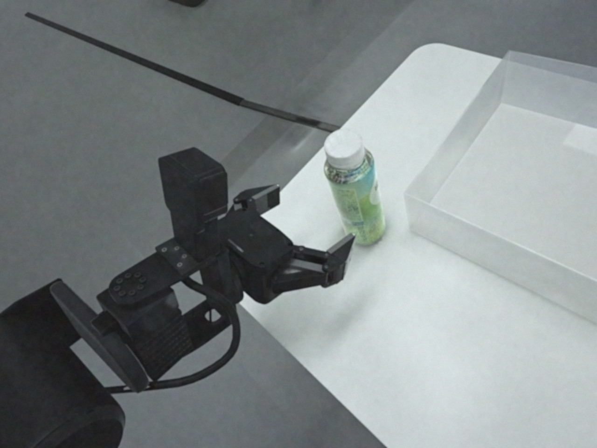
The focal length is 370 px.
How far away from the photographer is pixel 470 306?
1.424 feet

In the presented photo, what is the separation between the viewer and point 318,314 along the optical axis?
1.576 ft

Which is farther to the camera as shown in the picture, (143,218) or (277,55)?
(277,55)

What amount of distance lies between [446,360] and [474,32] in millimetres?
1845

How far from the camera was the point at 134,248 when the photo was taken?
5.584 ft

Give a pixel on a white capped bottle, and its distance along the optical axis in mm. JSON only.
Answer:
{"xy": [365, 201], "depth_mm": 418}

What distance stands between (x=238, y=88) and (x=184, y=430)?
1.674 m

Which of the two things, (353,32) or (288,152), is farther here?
(353,32)

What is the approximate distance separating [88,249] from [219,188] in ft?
5.949

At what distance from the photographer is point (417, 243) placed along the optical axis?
19.32 inches

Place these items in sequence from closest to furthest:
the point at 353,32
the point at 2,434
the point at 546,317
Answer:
the point at 2,434, the point at 546,317, the point at 353,32

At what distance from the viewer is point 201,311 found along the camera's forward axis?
350mm

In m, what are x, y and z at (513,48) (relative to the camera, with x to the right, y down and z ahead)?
(0.958, -0.784, 1.641)

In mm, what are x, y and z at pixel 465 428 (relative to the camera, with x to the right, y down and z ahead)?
(171, 210, 378)

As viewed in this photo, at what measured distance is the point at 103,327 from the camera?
0.259 metres

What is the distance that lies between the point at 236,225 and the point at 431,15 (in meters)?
2.038

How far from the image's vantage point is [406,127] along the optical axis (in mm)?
594

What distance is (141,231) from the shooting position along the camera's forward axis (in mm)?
1742
